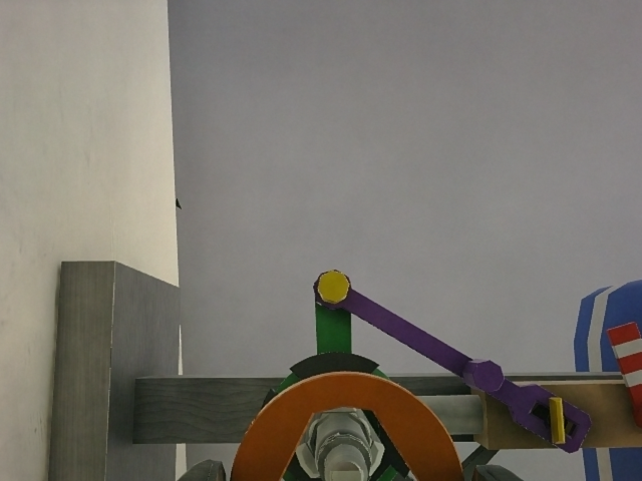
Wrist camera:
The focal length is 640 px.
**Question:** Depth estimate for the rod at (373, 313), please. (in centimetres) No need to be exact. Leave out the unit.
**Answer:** 30

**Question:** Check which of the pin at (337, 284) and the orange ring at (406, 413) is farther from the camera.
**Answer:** pin

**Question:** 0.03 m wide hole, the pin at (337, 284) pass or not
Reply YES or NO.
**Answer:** YES

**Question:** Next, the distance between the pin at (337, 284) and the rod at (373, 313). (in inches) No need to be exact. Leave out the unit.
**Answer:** 1

